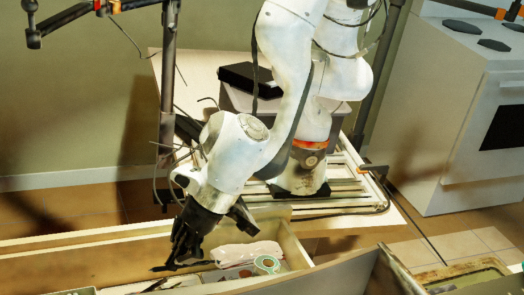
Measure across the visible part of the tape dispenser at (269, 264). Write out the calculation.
Physical size ≈ 6.7 cm
Edges: (253, 264), (280, 264)
Apparent size = 280 − 253 = 27 px
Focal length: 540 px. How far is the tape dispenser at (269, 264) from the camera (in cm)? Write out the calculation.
Distance = focal length × physical size / apparent size = 540 × 6.7 / 27 = 134.0 cm
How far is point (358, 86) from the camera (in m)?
1.319
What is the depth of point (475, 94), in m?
2.561
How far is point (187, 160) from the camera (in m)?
1.660
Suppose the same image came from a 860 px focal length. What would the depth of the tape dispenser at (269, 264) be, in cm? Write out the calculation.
Distance = focal length × physical size / apparent size = 860 × 6.7 / 27 = 213.4 cm
